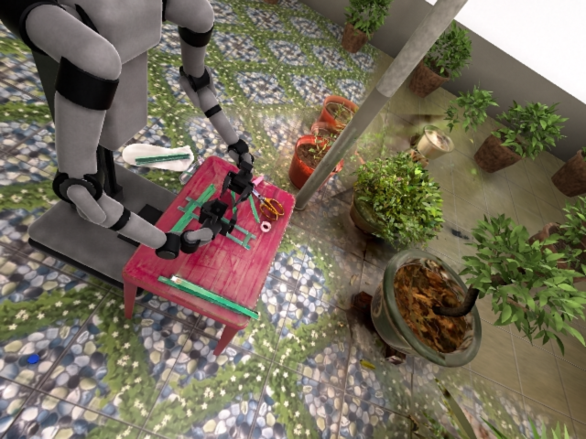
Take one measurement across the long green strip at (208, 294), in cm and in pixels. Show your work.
True size ~ 29.3 cm
Opposite edges: (175, 280), (259, 317)
Size in the image = sqrt((259 - 175)**2 + (317 - 280)**2) = 92 px
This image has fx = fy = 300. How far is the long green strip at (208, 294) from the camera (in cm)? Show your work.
Distance from the camera = focal length * true size / size in the image = 300 * 29.3 / 92 = 95.5 cm
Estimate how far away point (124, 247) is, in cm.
122.2
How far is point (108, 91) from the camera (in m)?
0.541
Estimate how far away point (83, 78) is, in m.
0.505
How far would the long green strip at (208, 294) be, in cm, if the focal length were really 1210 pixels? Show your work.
Distance from the camera = focal length * true size / size in the image = 1210 * 29.3 / 92 = 385.4 cm
